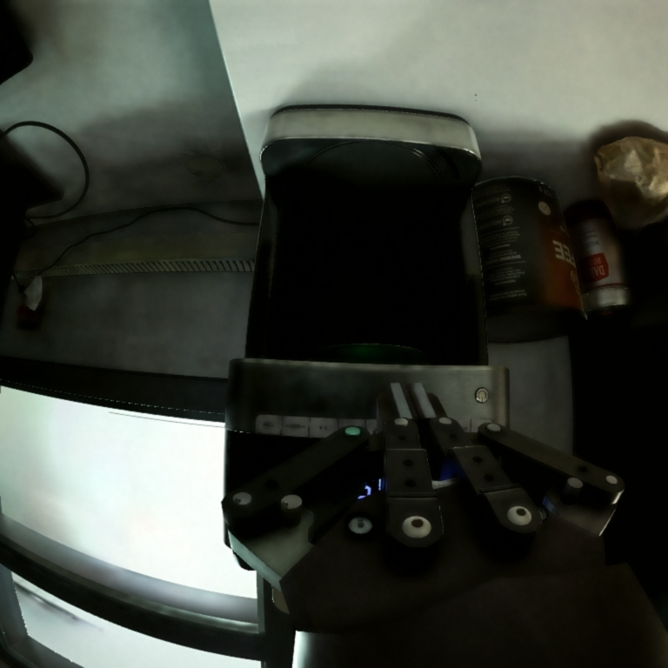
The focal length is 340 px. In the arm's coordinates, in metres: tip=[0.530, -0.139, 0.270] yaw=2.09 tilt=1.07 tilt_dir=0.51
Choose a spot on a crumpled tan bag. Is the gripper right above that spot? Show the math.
Crumpled tan bag: at (644, 183)
Where the gripper would land: (388, 78)
Offset right in the picture ≈ 0.261 m
Offset up in the picture ≈ -0.013 m
Picture right, in the arm's axes = (cos(yaw), sin(yaw)) = (cos(2.09), sin(2.09)) = (-0.496, 0.868)
Picture up, in the arm's axes = (-sin(yaw), cos(yaw)) = (-0.868, -0.496)
Move = offset right · picture right + offset up · picture up = 0.261 · (-0.496, 0.868) + (-0.013) · (-0.868, -0.496) = (-0.118, 0.233) m
Goal = tip + move = (0.530, -0.139) + (-0.118, 0.233) = (0.412, 0.094) m
Length of the move = √((-0.118)² + 0.233²) = 0.261 m
Lined up (within 0.02 m)? 0.261 ≥ 0.02, so no
